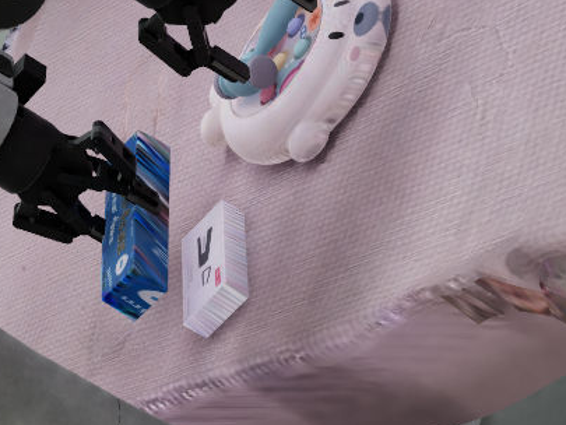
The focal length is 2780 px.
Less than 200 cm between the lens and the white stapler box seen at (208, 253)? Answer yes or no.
no
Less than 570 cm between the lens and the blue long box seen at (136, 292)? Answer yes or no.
yes
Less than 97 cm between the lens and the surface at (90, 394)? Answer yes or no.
no
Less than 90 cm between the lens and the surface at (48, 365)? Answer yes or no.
no
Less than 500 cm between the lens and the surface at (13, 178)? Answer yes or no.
yes
